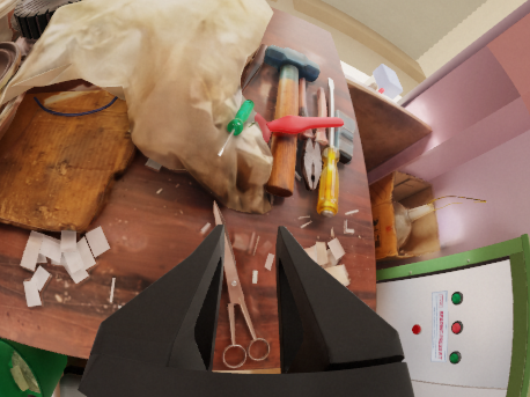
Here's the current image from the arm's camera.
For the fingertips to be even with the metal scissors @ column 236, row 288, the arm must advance 3in.
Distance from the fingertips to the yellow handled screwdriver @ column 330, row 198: 9in.
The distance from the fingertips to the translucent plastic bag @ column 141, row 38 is 9in.
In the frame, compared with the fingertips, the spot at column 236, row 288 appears lower.
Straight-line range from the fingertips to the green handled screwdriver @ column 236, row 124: 6in.
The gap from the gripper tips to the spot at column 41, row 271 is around 9in.
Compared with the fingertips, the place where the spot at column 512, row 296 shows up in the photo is lower.
